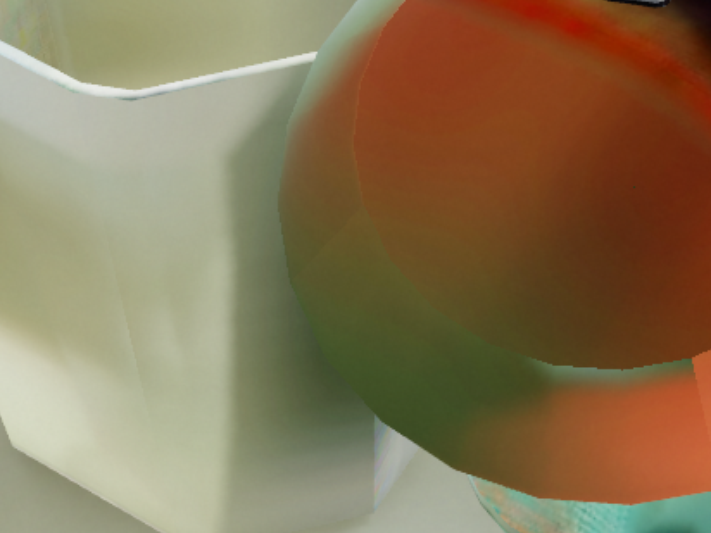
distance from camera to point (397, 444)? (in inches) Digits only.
50.5
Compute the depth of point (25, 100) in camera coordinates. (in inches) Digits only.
41.9
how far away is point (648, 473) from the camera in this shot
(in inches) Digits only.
27.5
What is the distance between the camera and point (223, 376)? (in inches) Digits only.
46.7
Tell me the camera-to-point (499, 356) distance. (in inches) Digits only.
27.1
